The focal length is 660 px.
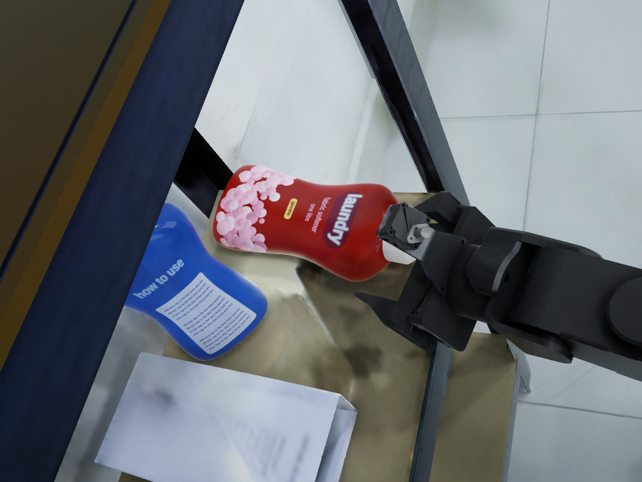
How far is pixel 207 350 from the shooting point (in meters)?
0.651

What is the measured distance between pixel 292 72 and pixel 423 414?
2.183ft

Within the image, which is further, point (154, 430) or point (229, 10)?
point (154, 430)

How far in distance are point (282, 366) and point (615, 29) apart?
1150 mm

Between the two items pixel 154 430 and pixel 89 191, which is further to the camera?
pixel 154 430

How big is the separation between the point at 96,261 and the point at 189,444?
1.300ft

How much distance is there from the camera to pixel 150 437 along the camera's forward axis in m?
0.598

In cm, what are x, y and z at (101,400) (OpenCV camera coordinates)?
(-23.2, 16.9, 69.8)

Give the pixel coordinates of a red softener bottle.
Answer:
[255,210]

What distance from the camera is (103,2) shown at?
9.68 inches

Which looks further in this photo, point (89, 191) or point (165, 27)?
point (165, 27)

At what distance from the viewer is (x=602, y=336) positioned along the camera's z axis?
0.408 m

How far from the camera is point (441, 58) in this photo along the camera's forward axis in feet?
5.035

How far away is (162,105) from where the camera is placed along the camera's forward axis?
252 mm

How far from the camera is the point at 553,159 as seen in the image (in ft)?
4.257

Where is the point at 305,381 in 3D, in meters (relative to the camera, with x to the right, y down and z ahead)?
(-0.015, 0.134, 0.627)

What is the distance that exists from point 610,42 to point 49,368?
143.7cm

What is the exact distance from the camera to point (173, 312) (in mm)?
590
